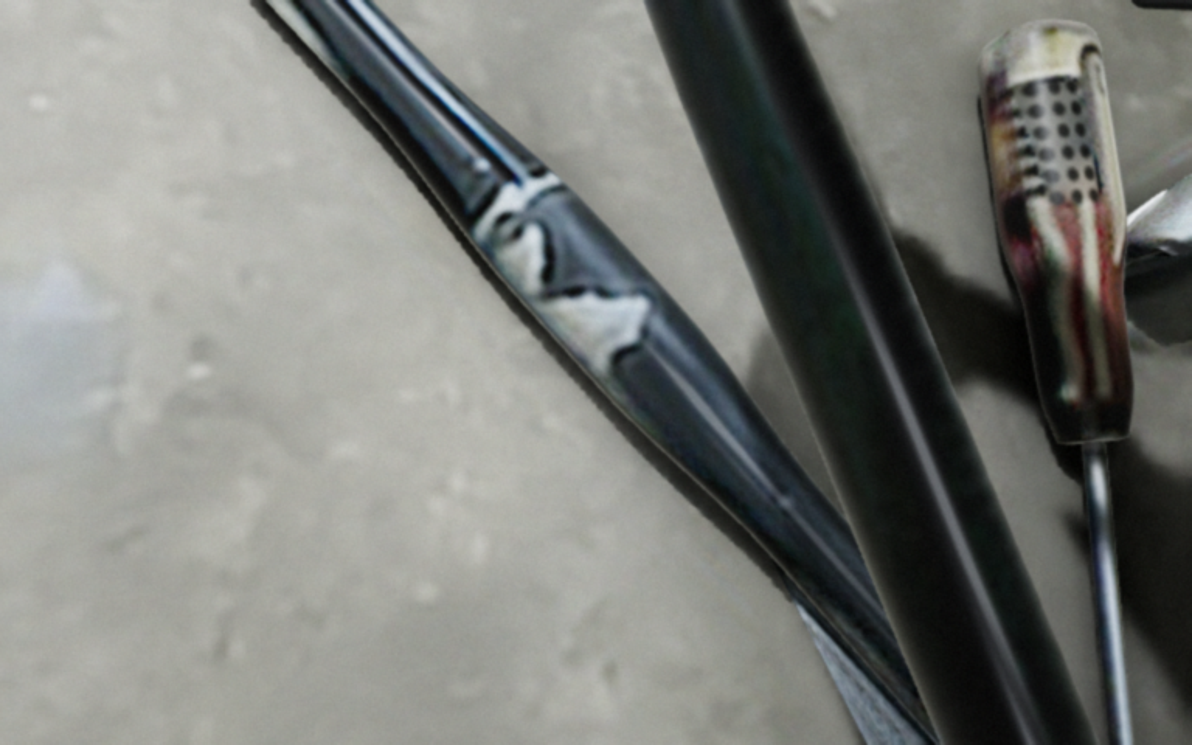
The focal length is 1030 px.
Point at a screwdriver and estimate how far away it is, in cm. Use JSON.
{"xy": [1084, 273], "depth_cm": 29.5}
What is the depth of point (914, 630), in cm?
15.9
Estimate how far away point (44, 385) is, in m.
0.257
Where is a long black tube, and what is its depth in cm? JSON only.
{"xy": [607, 281], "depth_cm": 26.1}
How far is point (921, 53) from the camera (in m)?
0.334
